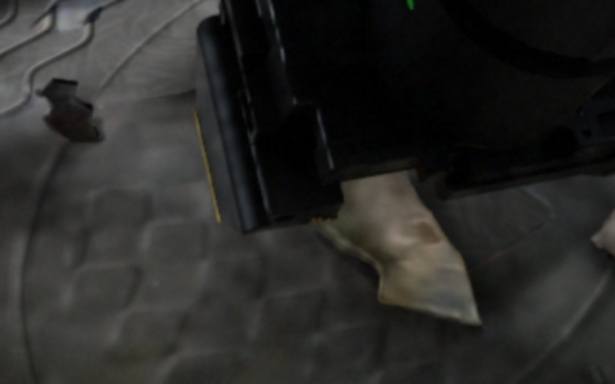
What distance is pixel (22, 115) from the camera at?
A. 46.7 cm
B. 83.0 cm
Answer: A
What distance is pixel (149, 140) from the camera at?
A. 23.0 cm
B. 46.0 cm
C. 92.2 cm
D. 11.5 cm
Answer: B
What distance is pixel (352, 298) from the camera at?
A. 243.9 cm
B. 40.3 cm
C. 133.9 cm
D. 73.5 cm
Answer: B
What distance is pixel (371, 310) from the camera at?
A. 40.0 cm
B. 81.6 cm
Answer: A
